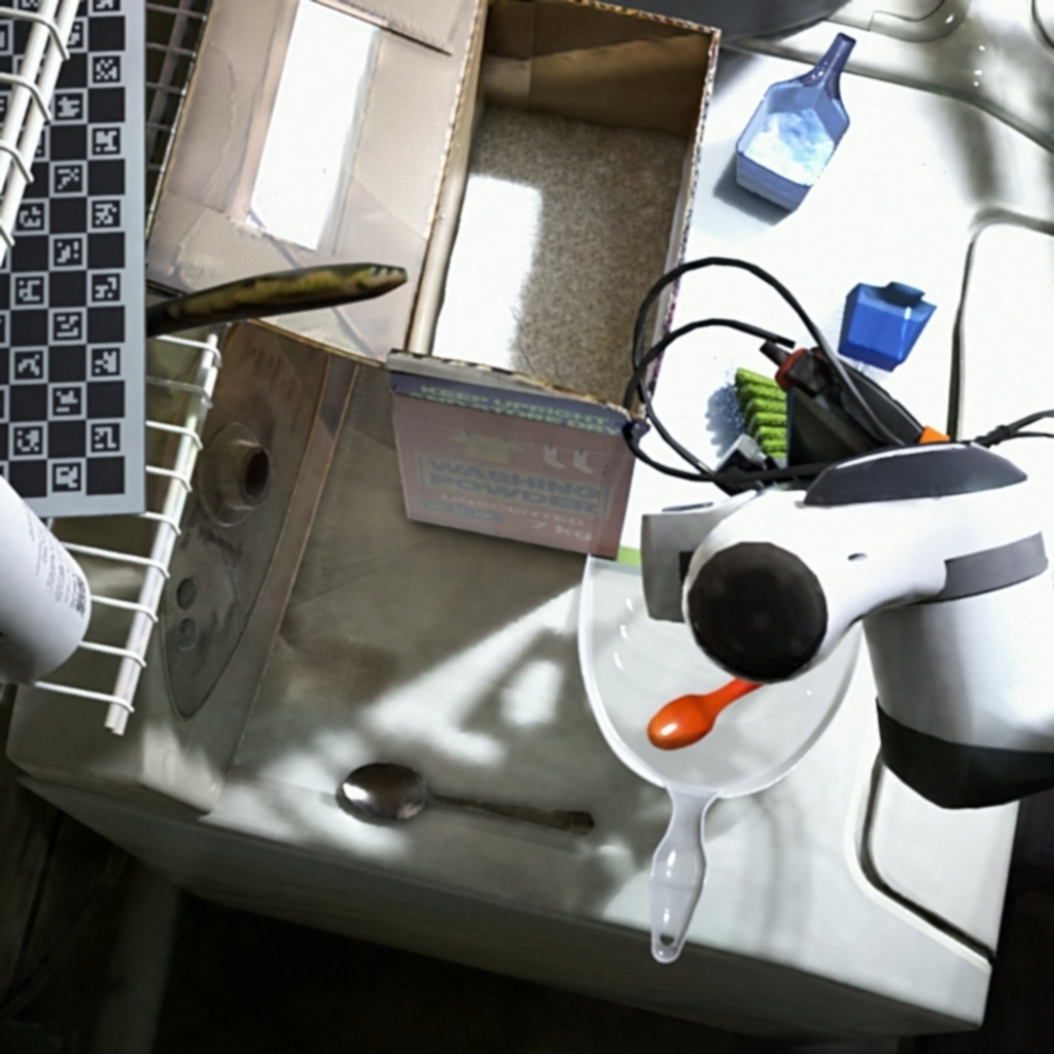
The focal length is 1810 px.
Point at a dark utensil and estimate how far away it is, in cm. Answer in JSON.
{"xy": [354, 278], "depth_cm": 94.8}
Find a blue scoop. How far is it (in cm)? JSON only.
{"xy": [890, 310], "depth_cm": 128.6}
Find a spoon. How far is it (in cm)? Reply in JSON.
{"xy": [390, 788], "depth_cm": 124.9}
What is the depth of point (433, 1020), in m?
2.07
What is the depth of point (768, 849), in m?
1.25
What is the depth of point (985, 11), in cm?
143.0
